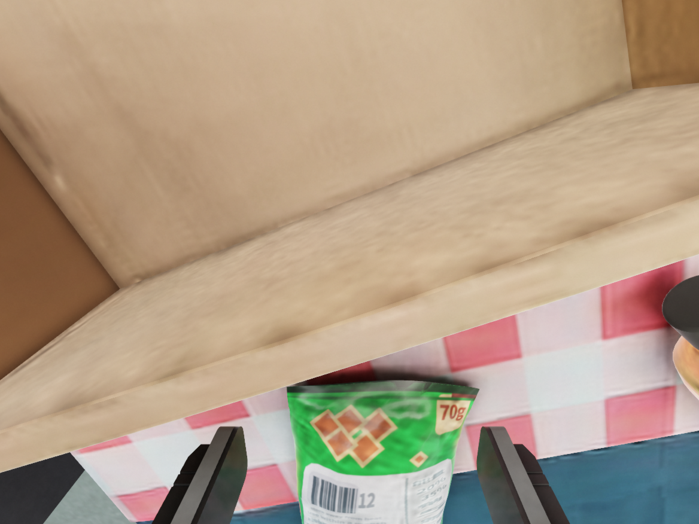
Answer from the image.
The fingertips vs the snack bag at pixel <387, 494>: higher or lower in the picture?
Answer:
Higher
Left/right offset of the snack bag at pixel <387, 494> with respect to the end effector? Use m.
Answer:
Right 0.013m
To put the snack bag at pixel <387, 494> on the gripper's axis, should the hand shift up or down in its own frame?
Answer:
Down
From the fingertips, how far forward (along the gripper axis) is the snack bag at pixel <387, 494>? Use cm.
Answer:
4.2cm
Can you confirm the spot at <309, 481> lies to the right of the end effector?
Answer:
No
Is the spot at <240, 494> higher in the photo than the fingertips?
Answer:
No
